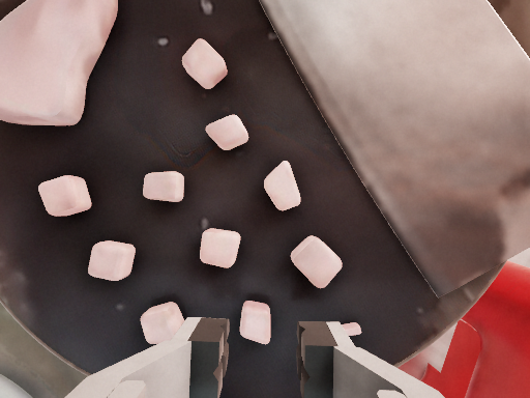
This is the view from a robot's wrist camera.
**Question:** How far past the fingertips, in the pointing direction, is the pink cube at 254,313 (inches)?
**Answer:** 0.6 in

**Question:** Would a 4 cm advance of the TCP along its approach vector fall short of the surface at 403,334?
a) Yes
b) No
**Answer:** b)

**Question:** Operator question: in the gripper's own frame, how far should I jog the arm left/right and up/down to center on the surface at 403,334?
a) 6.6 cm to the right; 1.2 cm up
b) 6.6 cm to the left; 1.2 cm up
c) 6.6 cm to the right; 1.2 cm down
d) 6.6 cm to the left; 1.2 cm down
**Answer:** c)

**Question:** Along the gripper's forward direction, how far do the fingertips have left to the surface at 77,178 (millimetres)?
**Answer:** 18 mm

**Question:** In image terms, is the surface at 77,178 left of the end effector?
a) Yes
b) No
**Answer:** a)

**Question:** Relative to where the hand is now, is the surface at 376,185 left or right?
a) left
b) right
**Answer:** b)

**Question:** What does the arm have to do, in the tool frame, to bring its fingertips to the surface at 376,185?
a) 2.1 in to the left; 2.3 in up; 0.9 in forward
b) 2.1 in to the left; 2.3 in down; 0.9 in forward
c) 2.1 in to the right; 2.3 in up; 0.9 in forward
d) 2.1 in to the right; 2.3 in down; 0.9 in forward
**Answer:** c)

